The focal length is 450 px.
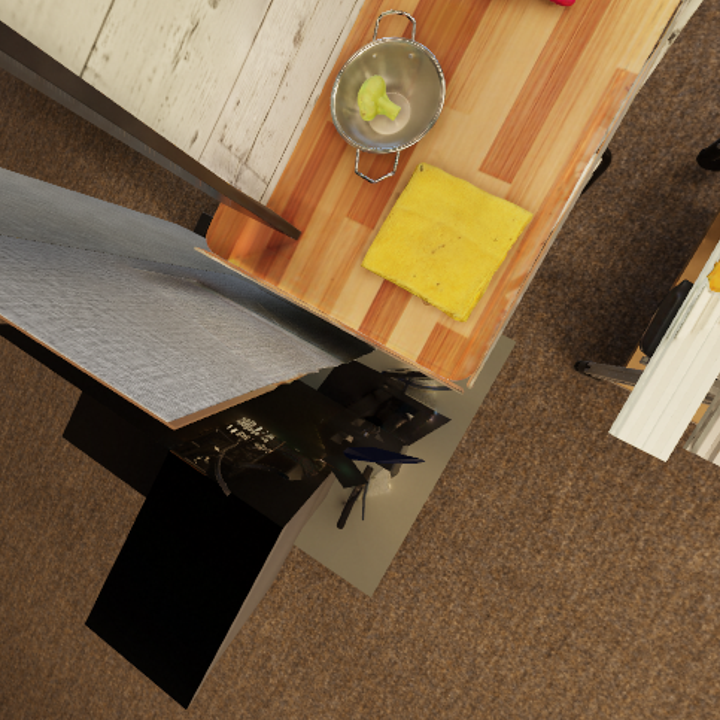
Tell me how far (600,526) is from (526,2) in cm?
84.5

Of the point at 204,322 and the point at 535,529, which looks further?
the point at 535,529

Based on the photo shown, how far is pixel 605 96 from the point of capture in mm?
361

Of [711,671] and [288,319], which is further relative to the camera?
[711,671]

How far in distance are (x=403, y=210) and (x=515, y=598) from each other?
827 millimetres

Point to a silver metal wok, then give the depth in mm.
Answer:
(427, 91), 377 mm

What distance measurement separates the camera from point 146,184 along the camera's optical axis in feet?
3.335

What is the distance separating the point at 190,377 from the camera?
22.7cm

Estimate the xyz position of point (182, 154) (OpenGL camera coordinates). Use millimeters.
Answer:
(-101, 117, -239)

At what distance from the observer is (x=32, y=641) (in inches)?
44.63

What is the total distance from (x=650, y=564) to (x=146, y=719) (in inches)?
45.54

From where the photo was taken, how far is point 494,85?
0.376m

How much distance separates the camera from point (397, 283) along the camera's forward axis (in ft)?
1.299

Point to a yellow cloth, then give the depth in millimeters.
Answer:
[425,254], 387 millimeters

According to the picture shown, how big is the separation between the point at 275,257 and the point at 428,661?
35.58 inches

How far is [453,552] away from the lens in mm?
926

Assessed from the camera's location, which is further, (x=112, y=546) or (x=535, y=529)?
(x=112, y=546)

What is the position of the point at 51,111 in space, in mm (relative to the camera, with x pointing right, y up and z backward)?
(-794, 643, -1058)

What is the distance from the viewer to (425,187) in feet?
1.243

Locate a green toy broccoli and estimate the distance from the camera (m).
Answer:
[371,87], 0.368 m
